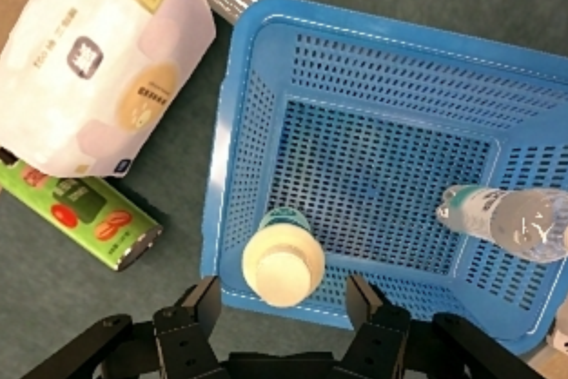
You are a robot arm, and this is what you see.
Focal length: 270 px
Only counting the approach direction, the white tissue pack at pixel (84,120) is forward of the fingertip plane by 4 inches.
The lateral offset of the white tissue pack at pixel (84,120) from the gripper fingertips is 7 inches to the left.
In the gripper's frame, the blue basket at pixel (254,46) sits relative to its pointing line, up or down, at 6 inches up.
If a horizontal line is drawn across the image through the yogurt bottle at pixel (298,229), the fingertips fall below it.
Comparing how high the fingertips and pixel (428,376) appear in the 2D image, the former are higher.
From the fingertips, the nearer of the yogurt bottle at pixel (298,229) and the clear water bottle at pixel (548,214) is the yogurt bottle.
